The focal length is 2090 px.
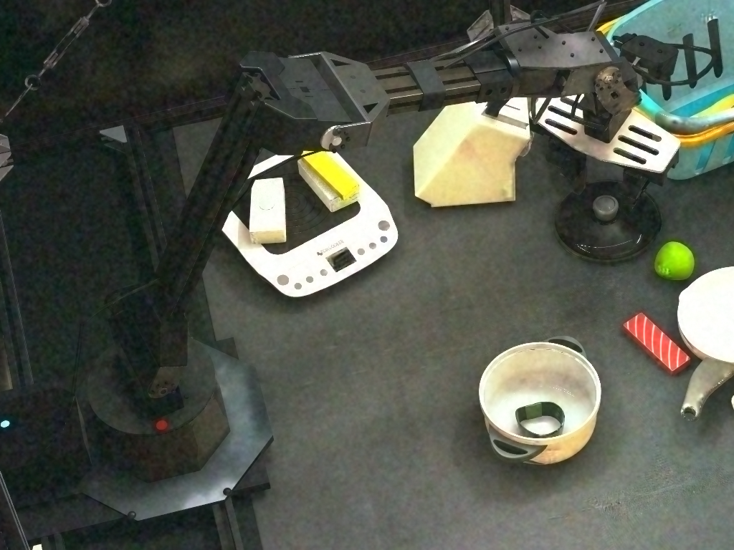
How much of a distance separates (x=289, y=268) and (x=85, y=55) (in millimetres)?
338

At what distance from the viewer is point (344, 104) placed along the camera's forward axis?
1834 millimetres

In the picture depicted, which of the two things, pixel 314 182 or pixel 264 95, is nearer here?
pixel 264 95

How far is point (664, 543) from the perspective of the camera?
76.79 inches

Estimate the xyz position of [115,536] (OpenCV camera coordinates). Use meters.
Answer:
(-0.241, 0.250, 2.006)

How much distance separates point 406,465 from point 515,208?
0.34 metres

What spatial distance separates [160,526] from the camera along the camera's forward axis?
2008 mm

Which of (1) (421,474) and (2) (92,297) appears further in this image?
(2) (92,297)

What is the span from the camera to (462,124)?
2.16m

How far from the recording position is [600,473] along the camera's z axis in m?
2.01

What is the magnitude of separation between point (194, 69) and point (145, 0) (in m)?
0.12

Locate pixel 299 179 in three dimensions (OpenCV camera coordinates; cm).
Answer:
(-7.2, -10.2, 223.4)

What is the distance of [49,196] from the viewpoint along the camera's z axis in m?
2.29

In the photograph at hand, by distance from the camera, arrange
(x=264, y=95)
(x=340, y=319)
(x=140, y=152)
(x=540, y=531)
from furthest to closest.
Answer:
(x=140, y=152), (x=340, y=319), (x=540, y=531), (x=264, y=95)

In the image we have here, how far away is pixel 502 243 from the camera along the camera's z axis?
2198 mm

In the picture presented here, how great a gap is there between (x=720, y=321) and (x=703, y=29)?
354mm

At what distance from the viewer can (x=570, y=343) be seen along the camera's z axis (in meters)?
2.05
